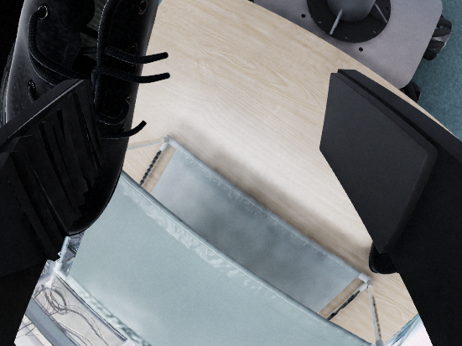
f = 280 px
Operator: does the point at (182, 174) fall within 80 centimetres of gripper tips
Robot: yes
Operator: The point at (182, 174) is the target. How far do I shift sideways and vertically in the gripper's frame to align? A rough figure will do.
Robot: left 5 centimetres / down 27 centimetres
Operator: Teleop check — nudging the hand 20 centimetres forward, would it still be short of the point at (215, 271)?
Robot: no
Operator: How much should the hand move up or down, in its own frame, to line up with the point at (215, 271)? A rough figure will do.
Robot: down 25 centimetres
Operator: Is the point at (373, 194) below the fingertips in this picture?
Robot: yes
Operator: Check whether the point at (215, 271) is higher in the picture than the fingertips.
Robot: no
